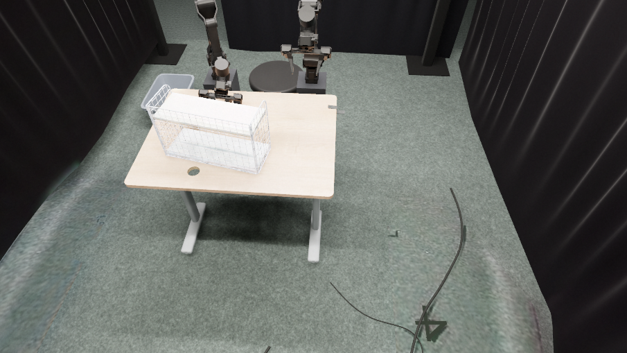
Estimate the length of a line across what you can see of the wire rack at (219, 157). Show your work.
Physical size ≈ 25.2 cm
Opposite edges: (202, 162), (212, 99)
Size in pixels = √((212 − 202)² + (162 − 99)²) = 64 px
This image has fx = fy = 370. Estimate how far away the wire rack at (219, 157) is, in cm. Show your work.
Depth = focal length × physical size / size in pixels = 370 × 25.2 / 64 = 145.7 cm
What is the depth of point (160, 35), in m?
3.056
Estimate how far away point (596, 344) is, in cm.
136.4
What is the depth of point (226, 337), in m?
1.690
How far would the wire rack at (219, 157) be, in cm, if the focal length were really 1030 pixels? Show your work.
Depth = focal length × physical size / size in pixels = 1030 × 25.2 / 64 = 405.6 cm
